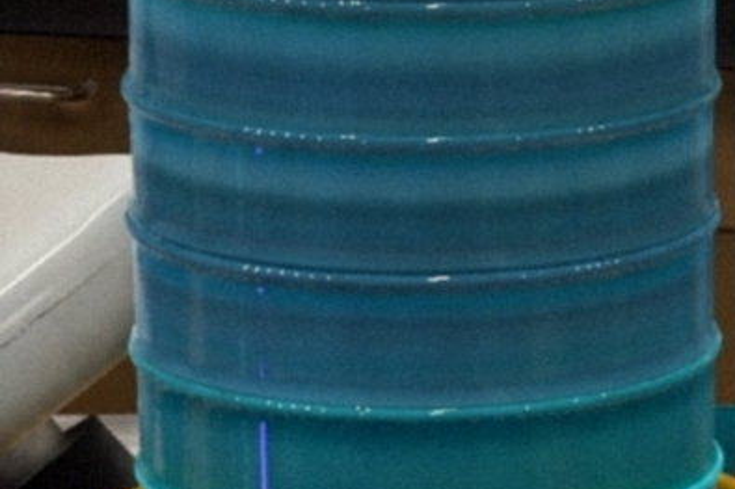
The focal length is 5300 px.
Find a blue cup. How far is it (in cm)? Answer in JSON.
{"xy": [521, 82], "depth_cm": 61.6}
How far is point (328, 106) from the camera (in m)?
0.615
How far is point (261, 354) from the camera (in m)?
0.626
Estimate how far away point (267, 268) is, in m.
0.622
